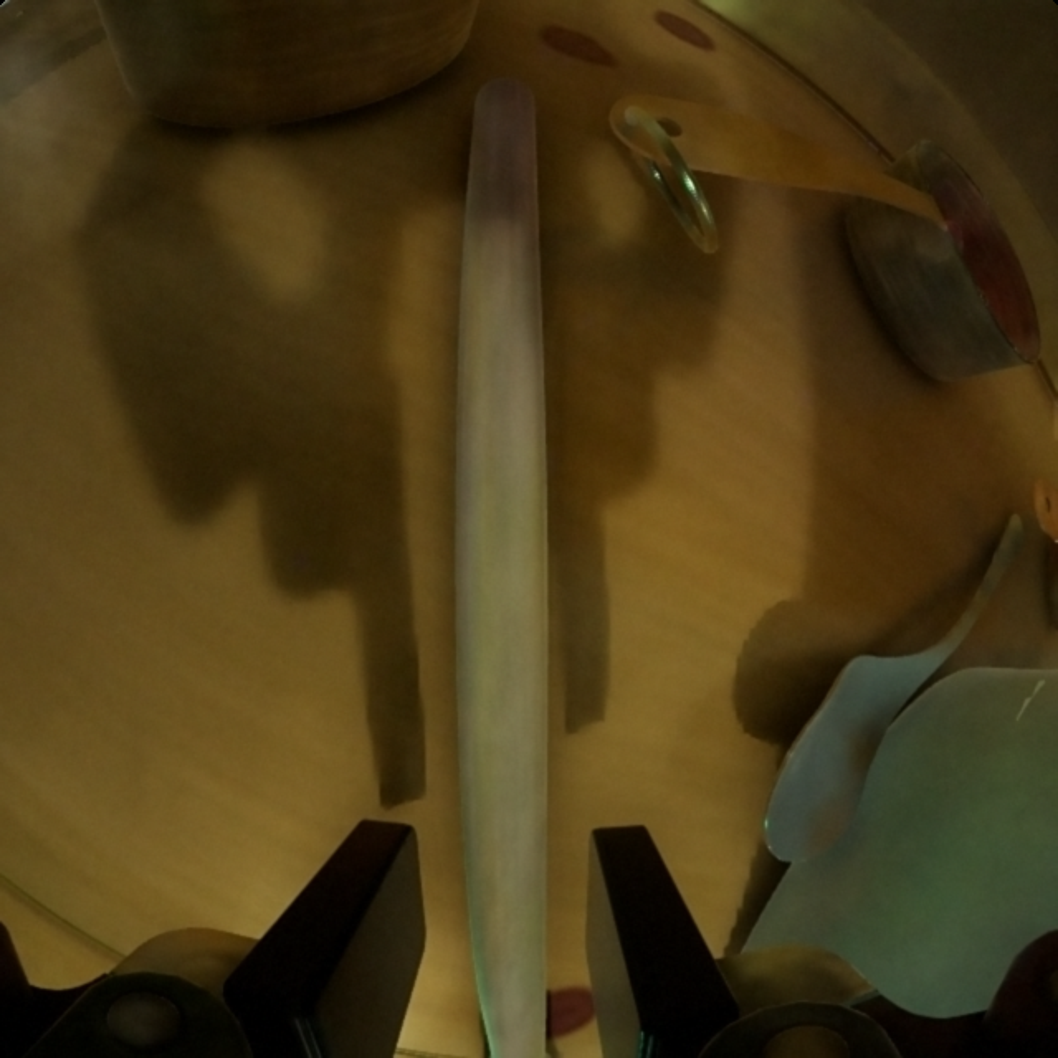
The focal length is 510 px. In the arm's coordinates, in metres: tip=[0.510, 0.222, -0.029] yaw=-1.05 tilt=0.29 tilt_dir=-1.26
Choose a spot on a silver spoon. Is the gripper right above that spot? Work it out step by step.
Silver spoon: pixel (845, 736)
Going straight down, the gripper lands at: (494, 871)
Offset right in the picture ≈ 0.080 m
Offset up in the picture ≈ 0.003 m
Picture right, in the arm's axes = (cos(yaw), sin(yaw)) = (cos(-1.05), sin(-1.05)) = (0.498, -0.867)
Picture up, in the arm's axes = (-sin(yaw), cos(yaw)) = (0.867, 0.498)
Move = offset right * picture right + offset up * picture up = 0.080 * (0.498, -0.867) + 0.003 * (0.867, 0.498) = (0.042, -0.068) m
Target = tip + move = (0.510, 0.222) + (0.042, -0.068) = (0.552, 0.154) m
Distance to move = sqrt(0.042^2 + (-0.068)^2) = 0.080 m
Lined up (within 0.02 m)? 0.080 >= 0.02, so no
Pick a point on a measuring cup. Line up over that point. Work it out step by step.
Measuring cup: pixel (918, 300)
Going straight down, the gripper lands at: (494, 871)
Offset right in the picture ≈ 0.108 m
Offset up in the picture ≈ 0.108 m
Picture right, in the arm's axes = (cos(yaw), sin(yaw)) = (cos(-1.05), sin(-1.05)) = (0.498, -0.867)
Picture up, in the arm's axes = (-sin(yaw), cos(yaw)) = (0.867, 0.498)
Move = offset right * picture right + offset up * picture up = 0.108 * (0.498, -0.867) + 0.108 * (0.867, 0.498) = (0.147, -0.040) m
Target = tip + move = (0.510, 0.222) + (0.147, -0.040) = (0.657, 0.182) m
Distance to move = sqrt(0.147^2 + (-0.040)^2) = 0.152 m
Already lined up (within 0.02 m)? 0.152 >= 0.02, so no
